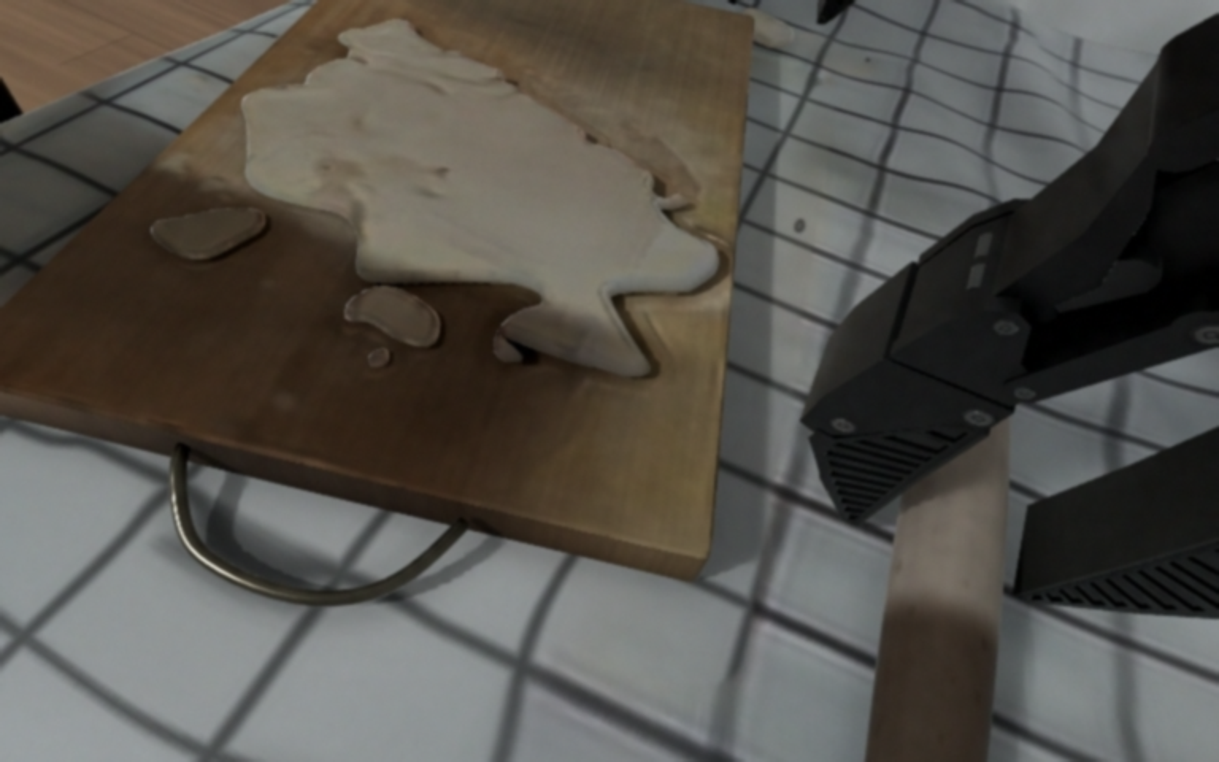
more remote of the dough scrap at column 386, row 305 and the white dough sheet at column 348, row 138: The white dough sheet.
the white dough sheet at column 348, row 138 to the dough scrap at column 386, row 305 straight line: 7.9 cm.
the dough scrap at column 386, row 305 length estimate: 2.7 cm.
